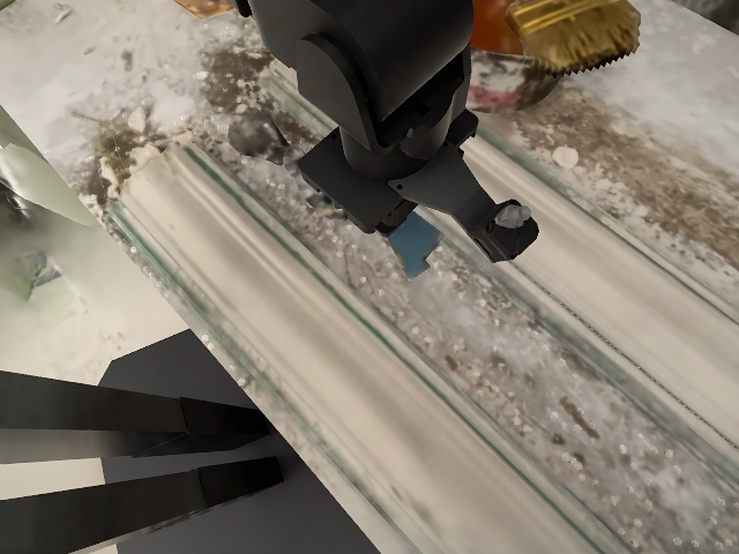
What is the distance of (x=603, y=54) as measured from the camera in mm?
380

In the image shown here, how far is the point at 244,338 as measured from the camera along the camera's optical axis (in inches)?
15.67

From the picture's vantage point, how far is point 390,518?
343 mm

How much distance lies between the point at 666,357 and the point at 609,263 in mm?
86

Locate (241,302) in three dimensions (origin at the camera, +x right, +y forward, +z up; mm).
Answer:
(-114, 408, -23)

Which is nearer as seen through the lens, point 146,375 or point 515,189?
point 515,189

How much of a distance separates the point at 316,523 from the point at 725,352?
29.40 inches

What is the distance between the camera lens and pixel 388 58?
7.23 inches

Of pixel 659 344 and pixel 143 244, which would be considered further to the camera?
pixel 143 244

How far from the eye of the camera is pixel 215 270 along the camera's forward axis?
421mm

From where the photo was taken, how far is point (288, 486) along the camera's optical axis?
887 millimetres

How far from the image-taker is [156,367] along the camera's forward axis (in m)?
0.989

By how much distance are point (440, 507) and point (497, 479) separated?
0.047 metres

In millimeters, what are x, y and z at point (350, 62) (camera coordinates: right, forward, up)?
(-8, 188, 88)

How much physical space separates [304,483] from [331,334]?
0.613 m

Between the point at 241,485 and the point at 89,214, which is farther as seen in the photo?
the point at 89,214

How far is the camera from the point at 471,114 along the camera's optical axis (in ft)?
0.945
